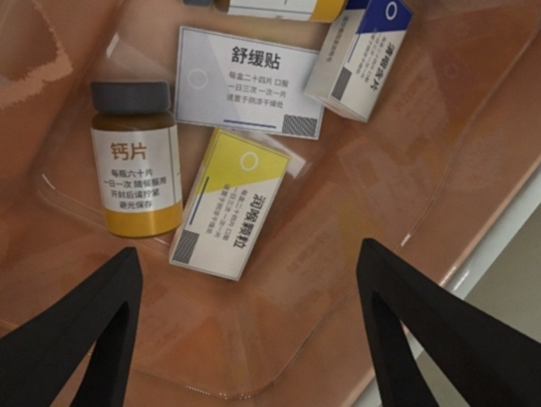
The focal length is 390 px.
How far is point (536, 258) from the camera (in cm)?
36.7
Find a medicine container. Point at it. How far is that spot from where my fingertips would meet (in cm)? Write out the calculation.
Where the fingertips would meet: at (250, 258), depth ≈ 11.4 cm
Medicine container: at (138, 156), depth ≈ 24.0 cm
Forward = object depth − fingertip depth = 24.0 − 11.4 = 12.6 cm
Right of the fingertips ≈ -7.6 cm
Down from the fingertips ≈ -4.6 cm
Distance = √(forward² + right² + down²) = √(12.6² + (-7.6)² + (-4.6)²) = 15.4 cm
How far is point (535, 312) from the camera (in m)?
0.35
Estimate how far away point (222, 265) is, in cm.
31.2
